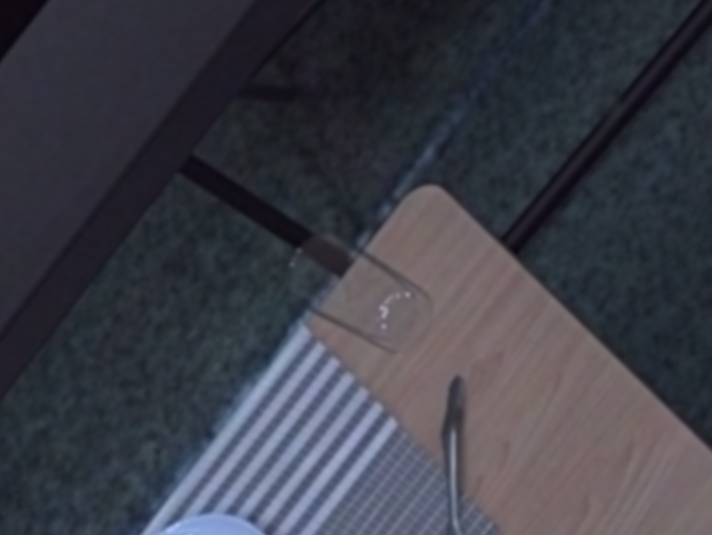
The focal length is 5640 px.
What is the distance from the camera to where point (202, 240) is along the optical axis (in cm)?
560.7

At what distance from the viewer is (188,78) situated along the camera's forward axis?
238.9 cm

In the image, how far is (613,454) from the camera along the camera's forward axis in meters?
4.175

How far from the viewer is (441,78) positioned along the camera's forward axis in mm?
5478

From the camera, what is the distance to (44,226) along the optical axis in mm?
2411

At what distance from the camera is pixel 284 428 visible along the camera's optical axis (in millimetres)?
4398

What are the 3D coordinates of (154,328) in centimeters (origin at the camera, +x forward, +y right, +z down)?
(560.3, -20.0, 6.0)

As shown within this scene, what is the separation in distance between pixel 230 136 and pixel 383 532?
1396 mm

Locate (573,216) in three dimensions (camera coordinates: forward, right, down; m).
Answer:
(5.299, 0.204, -0.048)

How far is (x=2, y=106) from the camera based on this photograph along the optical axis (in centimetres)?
245.8

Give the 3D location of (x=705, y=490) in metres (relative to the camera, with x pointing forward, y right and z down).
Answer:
(4.106, 0.253, 0.161)

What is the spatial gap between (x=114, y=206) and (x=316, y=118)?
10.407ft

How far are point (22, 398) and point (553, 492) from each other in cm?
156.5

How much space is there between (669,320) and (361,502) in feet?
2.997

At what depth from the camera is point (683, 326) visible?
203.19 inches

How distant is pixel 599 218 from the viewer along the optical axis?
527.7cm
